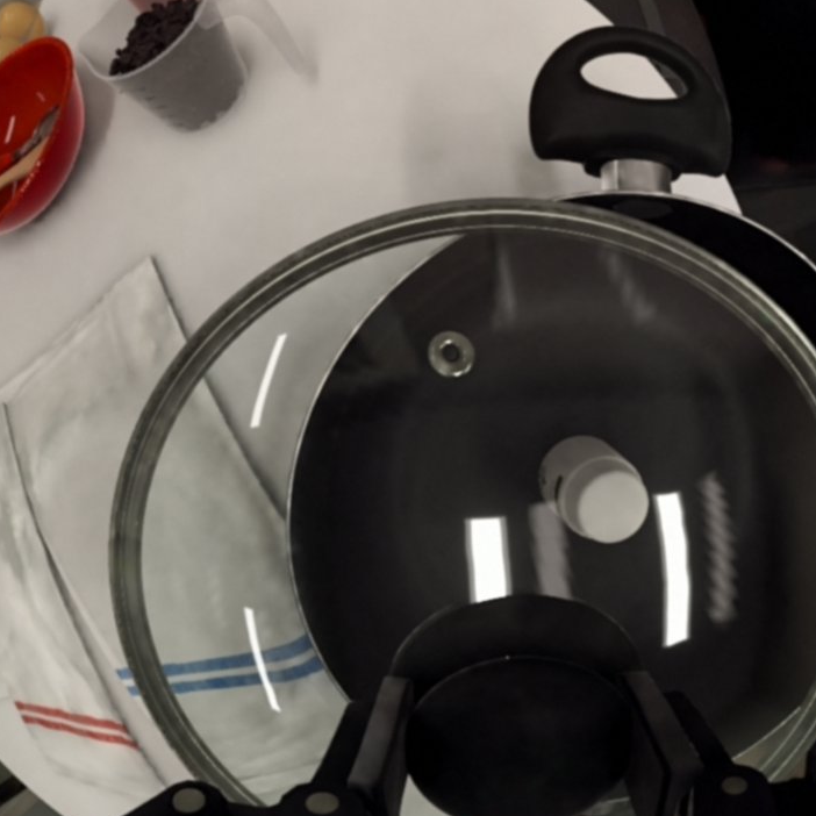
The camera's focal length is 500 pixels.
Figure out the three-component gripper-frame offset to the measuring cup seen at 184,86.
[A] left: 16.9 cm, down: 23.1 cm, forward: 10.5 cm [B] left: 16.9 cm, up: 23.1 cm, forward: 10.5 cm [C] right: 16.9 cm, down: 23.1 cm, forward: 10.5 cm [D] right: 16.9 cm, up: 23.1 cm, forward: 10.5 cm
[B]
Give me the side offset to the white towel seen at 5,602, measured from the fingertips.
[A] right: 38.4 cm [B] left: 38.4 cm
[B]
How far past the fingertips, in the pointing direction, is the white towel seen at 5,602?
[A] 8.7 cm [B] 15.1 cm
[B]
